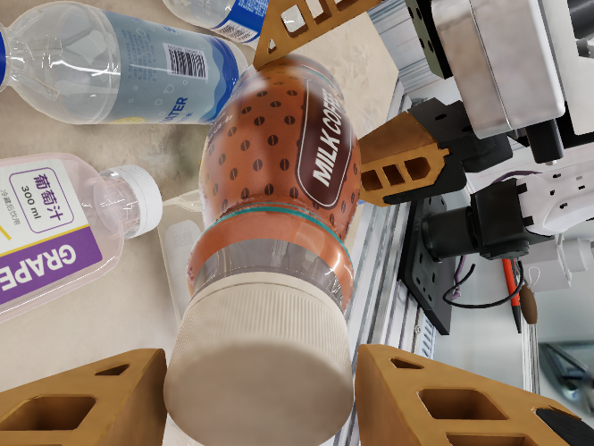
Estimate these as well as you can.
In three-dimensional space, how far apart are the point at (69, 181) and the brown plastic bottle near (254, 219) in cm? ~14.9 centimetres
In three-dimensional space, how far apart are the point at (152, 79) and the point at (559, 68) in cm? ~20.0 centimetres
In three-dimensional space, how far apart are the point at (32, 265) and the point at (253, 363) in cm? ~15.7 centimetres
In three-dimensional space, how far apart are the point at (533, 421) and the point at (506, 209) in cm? ~49.7 centimetres
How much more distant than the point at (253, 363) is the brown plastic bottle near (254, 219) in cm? ~2.3 centimetres
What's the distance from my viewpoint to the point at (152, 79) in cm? ~24.6 centimetres
